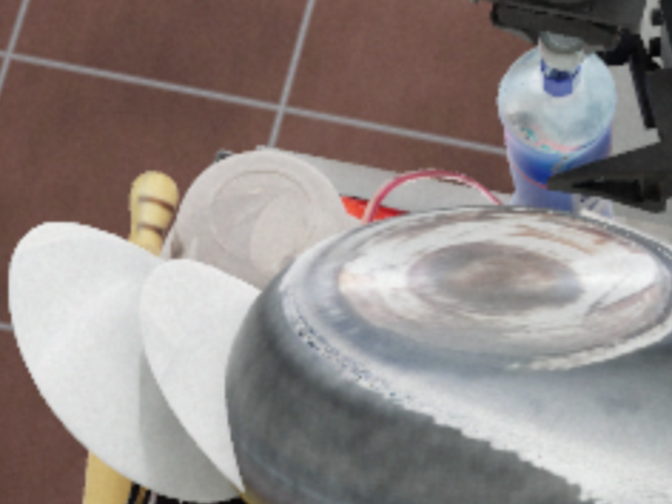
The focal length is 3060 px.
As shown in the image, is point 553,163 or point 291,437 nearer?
point 291,437

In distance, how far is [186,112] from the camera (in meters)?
3.21

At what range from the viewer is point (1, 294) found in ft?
10.28

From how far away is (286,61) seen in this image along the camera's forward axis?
3223 mm

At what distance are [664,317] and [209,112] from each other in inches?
66.21

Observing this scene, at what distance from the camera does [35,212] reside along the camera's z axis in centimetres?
316.9

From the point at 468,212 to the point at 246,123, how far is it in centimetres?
153.5

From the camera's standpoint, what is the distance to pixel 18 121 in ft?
10.54

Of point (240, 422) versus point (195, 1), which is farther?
point (195, 1)

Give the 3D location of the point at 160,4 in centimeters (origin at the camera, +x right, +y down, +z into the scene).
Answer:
(-18.7, -26.4, 325.8)

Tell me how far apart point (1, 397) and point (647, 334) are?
5.340ft

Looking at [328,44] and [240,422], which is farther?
[328,44]

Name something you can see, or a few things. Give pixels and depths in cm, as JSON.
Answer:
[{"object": "wok", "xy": [519, 405], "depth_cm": 149.7}, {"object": "white plates", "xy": [186, 331], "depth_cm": 163.2}]

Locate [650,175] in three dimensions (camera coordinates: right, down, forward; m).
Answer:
(0.197, -0.048, 1.926)

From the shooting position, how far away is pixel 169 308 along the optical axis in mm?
1646

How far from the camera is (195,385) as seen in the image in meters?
1.60

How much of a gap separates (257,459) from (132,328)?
0.547ft

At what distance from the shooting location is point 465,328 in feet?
5.07
